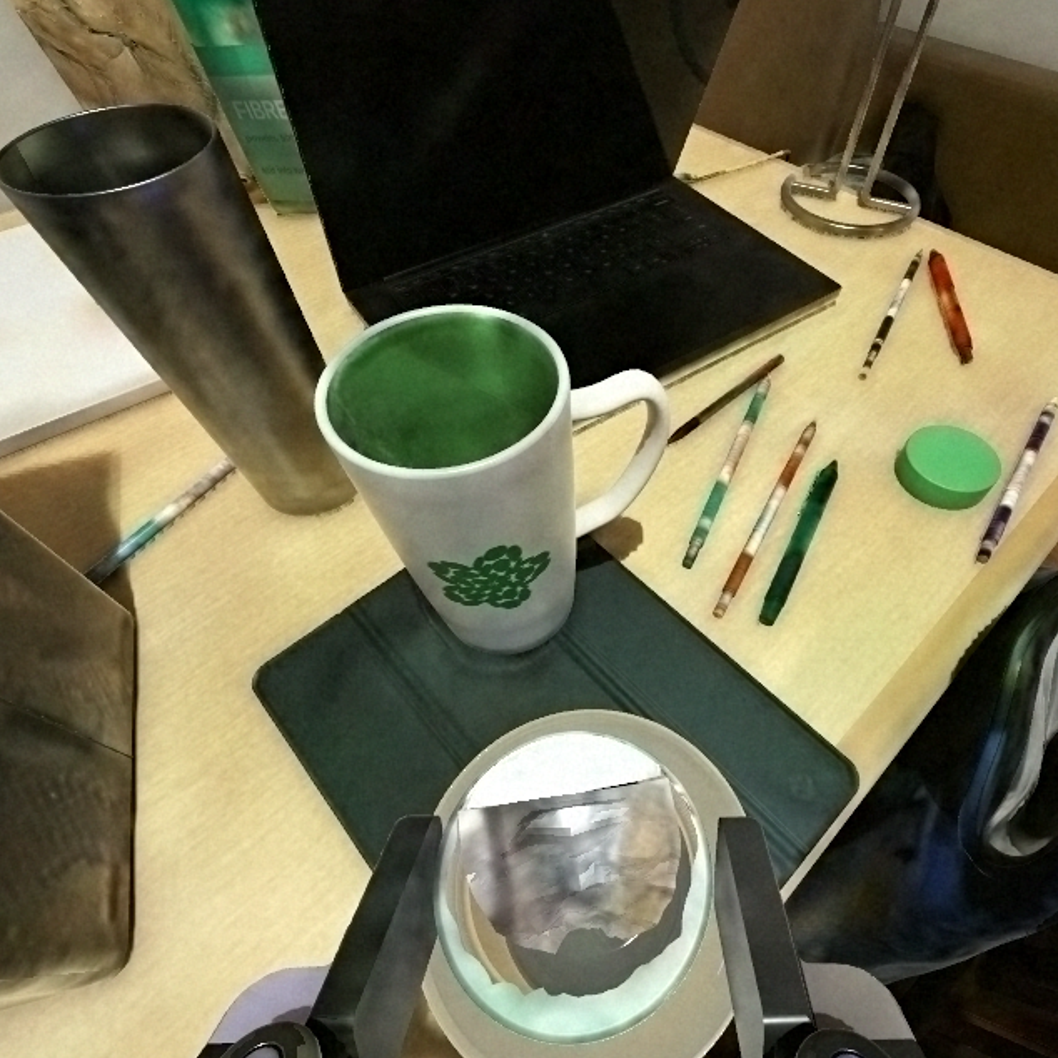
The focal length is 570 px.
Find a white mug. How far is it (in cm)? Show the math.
Position in the image: (431, 384)
Edge pixels: (323, 369), (593, 530)
Apparent size = √((593 − 323)² + (530 − 369)²) = 314 px
Actual size ≈ 13.2 cm
Distance = focal length × actual size ÷ apparent size = 570 × 13.2 ÷ 314 = 24.0 cm
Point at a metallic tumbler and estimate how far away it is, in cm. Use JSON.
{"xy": [186, 217], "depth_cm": 22.1}
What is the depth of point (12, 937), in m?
0.194
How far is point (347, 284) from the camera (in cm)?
45.8
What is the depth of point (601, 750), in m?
0.109
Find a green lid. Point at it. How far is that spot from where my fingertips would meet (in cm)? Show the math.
Where the fingertips would meet: pixel (576, 845), depth ≈ 11.2 cm
Green lid: pixel (940, 473), depth ≈ 36.4 cm
Forward = object depth − fingertip depth = 36.4 − 11.2 = 25.2 cm
Right of the fingertips ≈ 21.8 cm
Down from the fingertips ≈ -11.9 cm
Distance = √(forward² + right² + down²) = √(25.2² + 21.8² + (-11.9)²) = 35.4 cm
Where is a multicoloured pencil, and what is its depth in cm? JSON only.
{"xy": [1032, 456], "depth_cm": 38.4}
